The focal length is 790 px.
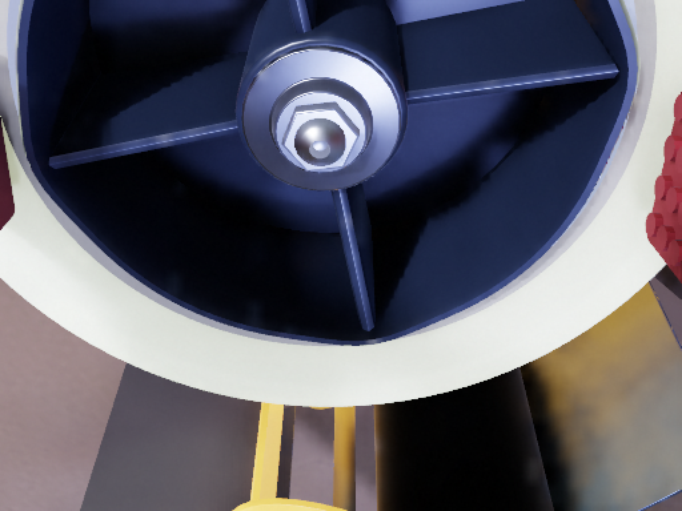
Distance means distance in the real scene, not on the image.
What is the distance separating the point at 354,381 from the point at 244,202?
3.5 centimetres

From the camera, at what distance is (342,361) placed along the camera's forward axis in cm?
12.4

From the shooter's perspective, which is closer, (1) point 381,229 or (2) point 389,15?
(2) point 389,15

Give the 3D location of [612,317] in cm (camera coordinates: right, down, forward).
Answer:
(5.9, 1.3, 17.3)

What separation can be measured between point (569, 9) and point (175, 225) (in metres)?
0.065

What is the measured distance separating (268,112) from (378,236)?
0.153 ft

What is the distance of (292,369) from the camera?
0.125m

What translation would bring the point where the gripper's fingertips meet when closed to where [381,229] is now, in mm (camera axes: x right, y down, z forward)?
(8, 14, 29)

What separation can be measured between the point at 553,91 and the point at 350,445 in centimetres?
10.1

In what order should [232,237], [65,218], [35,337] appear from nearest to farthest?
[65,218], [232,237], [35,337]

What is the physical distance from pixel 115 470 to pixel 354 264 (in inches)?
2.90

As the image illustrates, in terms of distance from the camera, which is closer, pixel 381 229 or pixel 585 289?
pixel 585 289

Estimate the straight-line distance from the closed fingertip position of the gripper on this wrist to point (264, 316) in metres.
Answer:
0.031

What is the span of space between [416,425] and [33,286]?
0.263 feet

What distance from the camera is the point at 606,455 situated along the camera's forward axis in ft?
0.501

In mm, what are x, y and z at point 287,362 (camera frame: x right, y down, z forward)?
(-8, 17, 125)

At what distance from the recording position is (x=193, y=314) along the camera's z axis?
4.67 inches

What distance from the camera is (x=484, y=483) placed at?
0.476 feet

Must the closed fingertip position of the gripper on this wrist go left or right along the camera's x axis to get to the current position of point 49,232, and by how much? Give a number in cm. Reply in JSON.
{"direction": "left", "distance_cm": 3.9}

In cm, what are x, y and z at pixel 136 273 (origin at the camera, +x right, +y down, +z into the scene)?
(-2.8, 0.2, 10.9)

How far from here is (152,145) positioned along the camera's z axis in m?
0.100

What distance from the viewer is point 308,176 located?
3.92 inches

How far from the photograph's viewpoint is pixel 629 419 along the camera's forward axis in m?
0.154

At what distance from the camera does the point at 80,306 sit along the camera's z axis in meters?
0.118

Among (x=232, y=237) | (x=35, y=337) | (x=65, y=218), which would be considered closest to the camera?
(x=65, y=218)

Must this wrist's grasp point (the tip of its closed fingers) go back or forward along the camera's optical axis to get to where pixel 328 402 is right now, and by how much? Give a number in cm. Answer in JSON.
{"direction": "forward", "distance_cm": 2.1}

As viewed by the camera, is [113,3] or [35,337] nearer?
[113,3]
